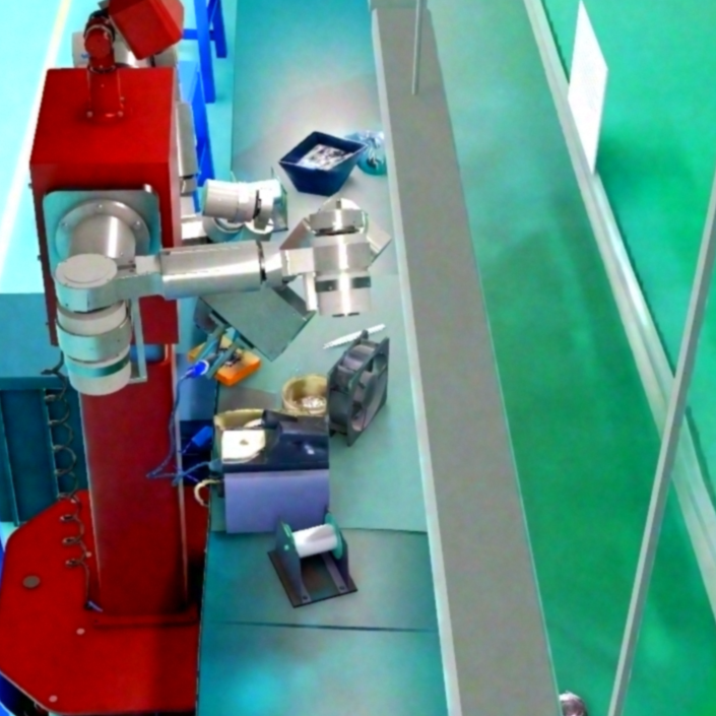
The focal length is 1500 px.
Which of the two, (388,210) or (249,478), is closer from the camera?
(249,478)

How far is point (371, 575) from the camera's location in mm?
2045

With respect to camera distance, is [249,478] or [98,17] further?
[249,478]

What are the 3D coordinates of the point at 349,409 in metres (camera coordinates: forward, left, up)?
(2.201, 0.012, -0.076)

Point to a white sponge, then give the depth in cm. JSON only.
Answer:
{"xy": [252, 444], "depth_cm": 207.7}

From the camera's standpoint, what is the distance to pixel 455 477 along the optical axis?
0.916 m

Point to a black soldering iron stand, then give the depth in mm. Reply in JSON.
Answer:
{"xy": [309, 449], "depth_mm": 2046}

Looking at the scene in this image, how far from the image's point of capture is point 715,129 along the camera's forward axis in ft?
10.049

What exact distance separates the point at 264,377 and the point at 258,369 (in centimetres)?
2.3

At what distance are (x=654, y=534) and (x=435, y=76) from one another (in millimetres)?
921

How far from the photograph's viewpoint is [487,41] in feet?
11.028

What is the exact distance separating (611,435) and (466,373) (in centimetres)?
133.5

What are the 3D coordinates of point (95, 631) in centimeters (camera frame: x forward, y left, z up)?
(246.7, 43.1, -44.9)

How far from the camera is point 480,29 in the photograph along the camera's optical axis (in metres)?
3.406

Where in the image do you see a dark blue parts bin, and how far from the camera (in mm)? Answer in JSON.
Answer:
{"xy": [334, 182], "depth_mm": 2802}

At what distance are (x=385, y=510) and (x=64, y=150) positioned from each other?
0.675m

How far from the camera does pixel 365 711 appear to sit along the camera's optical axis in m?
1.860

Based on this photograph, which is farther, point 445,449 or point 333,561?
point 333,561

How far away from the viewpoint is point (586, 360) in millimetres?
2439

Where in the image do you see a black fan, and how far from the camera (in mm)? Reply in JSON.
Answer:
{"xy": [361, 367], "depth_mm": 2197}

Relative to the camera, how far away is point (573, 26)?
342.9cm
